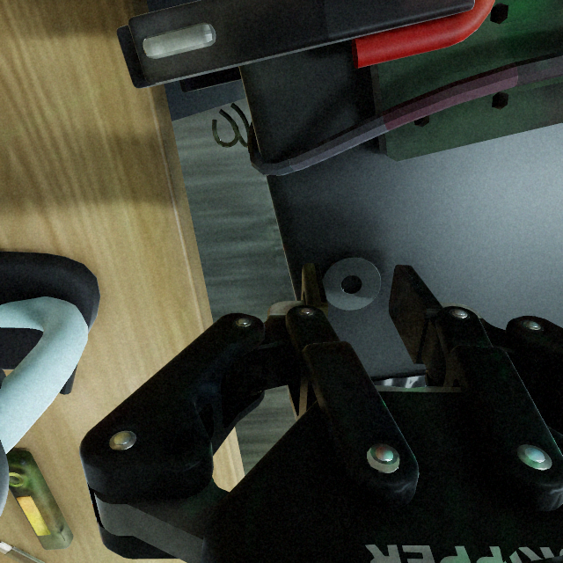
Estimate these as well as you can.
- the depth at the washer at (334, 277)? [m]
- 0.176 metres
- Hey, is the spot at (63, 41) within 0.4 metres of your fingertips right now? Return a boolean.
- True
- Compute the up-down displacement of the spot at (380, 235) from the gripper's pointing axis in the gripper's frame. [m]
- 0.018 metres up
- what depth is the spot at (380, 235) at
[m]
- 0.170 metres
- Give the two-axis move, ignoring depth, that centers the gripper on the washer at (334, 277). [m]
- 0.007 metres left / 0.000 metres up
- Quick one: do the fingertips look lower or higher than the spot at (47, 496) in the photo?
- Higher
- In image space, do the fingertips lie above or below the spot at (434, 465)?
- Above
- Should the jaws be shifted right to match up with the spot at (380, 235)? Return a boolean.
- True
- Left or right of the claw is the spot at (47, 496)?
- Left
